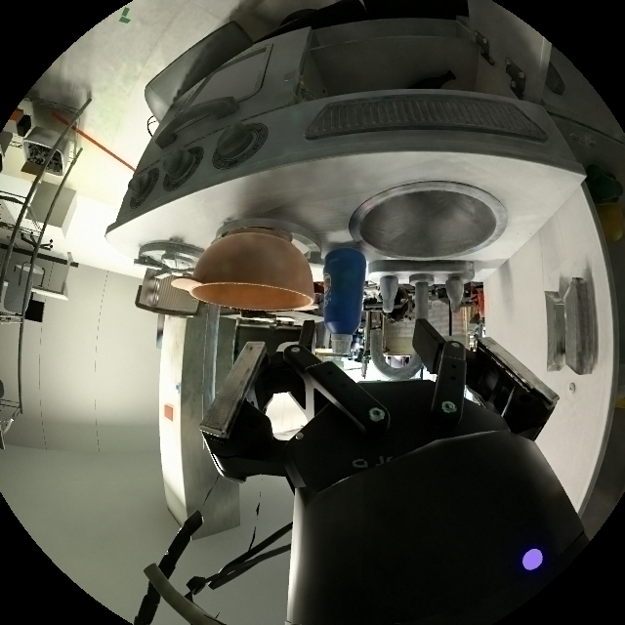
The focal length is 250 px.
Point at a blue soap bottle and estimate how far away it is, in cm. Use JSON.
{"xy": [349, 288], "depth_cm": 27.1}
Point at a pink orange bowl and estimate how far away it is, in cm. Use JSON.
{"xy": [261, 273], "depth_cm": 17.7}
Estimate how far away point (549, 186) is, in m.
0.107
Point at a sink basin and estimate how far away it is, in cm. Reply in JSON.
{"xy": [438, 216], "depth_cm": 26.1}
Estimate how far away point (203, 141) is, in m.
0.203
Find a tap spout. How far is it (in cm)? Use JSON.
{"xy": [395, 372], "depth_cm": 33.4}
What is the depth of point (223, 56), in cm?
18.8
